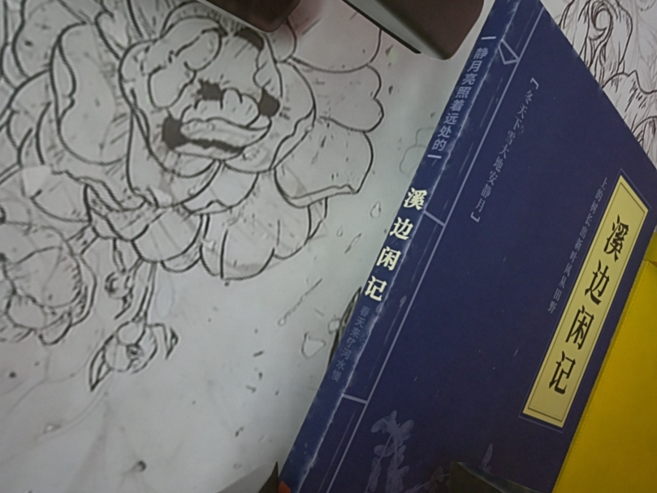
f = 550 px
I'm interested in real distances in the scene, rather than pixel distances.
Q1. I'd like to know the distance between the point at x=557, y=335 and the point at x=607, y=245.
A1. 3.9 cm.

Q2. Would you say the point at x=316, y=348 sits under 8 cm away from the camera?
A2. No.

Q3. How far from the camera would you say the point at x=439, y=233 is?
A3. 14.5 cm.

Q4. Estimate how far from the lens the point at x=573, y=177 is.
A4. 17.8 cm.

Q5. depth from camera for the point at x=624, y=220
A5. 20.6 cm.

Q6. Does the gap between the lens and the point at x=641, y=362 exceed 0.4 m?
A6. No.

